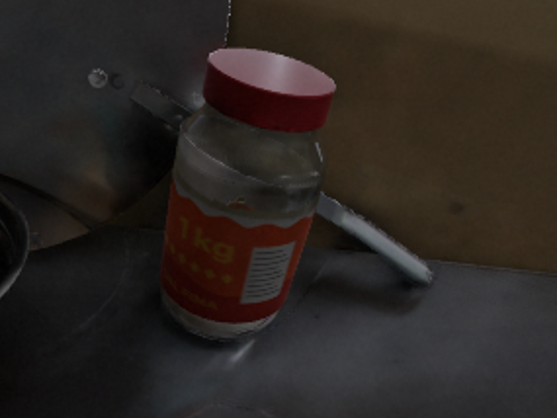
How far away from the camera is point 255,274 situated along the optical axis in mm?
309

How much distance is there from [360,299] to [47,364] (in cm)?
24.5

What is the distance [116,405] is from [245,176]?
0.503ft

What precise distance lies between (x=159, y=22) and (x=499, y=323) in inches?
14.28

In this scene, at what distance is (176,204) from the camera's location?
306 mm

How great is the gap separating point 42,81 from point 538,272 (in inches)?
19.33

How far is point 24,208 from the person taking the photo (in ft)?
1.162

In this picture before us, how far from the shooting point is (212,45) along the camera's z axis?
35.0 cm

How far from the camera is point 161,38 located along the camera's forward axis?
13.46 inches

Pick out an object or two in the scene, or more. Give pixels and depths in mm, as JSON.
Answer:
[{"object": "clear container", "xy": [217, 237], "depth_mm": 294}]

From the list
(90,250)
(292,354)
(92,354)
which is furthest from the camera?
(90,250)

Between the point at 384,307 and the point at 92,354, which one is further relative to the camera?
the point at 384,307

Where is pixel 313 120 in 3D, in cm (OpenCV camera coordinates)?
(1.9, -4.7, 27.9)

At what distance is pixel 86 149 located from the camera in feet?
1.154

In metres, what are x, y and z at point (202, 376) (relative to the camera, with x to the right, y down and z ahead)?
(-0.050, 0.109, 0.314)

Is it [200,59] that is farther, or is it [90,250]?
[90,250]

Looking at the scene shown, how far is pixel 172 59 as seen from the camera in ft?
1.139

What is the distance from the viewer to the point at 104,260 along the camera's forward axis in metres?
0.387
